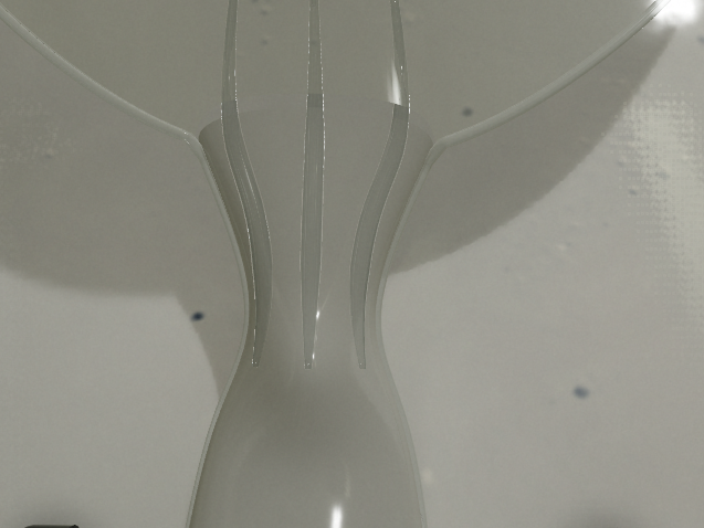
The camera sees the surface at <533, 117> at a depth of sixteen centimetres.
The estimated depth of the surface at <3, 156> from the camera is sixteen centimetres.
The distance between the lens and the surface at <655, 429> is fourteen centimetres.
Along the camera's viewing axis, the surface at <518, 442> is fourteen centimetres out.
